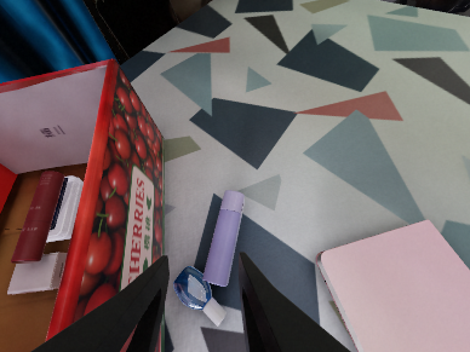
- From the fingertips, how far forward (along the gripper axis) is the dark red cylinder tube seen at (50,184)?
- 0.121 m
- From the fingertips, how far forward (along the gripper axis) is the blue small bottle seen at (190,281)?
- 0.058 m
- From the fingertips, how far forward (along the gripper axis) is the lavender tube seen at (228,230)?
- 0.070 m
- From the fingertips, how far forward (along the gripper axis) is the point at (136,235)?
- 0.049 m
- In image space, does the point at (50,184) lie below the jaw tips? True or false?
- false
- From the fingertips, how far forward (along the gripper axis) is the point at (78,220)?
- 0.010 m
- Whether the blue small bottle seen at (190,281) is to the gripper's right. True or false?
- false
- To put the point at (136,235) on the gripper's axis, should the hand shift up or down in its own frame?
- down
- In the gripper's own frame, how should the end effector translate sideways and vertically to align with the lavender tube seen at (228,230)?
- right by 0.017 m / down by 0.030 m
